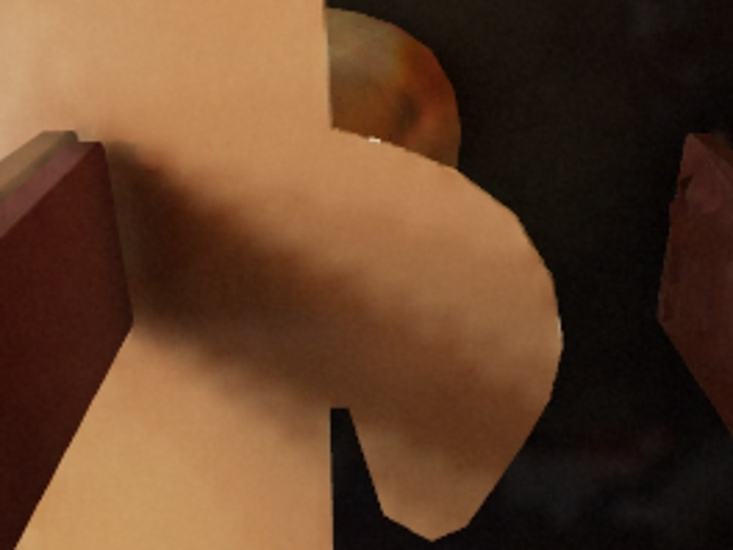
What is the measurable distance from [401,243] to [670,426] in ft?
0.198

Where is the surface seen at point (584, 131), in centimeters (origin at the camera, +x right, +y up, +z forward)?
(2.7, 1.8, 9.2)

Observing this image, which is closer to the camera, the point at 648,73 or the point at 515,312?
the point at 515,312

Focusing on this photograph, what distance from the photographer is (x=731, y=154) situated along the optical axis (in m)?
0.068

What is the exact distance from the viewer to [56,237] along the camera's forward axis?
0.209 feet

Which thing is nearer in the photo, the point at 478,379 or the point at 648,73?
the point at 478,379

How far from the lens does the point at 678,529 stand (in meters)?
0.110

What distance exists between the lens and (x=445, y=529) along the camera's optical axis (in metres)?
0.075

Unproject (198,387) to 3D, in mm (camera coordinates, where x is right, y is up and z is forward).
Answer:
(-19, -12, 85)

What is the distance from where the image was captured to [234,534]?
9.4 cm

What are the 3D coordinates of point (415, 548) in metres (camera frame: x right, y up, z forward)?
(0.009, -0.049, 0.141)

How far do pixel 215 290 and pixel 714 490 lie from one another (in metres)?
0.073

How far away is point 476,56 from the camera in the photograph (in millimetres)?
95

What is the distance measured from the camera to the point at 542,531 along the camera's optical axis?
124 mm

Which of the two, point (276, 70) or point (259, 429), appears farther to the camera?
point (259, 429)

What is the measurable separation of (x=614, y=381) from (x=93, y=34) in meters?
0.078

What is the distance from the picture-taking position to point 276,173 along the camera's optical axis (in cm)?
6.7

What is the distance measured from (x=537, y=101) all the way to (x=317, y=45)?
4.3cm

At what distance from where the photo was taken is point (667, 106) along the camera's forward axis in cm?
8.6

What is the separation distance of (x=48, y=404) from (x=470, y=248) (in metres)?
0.036
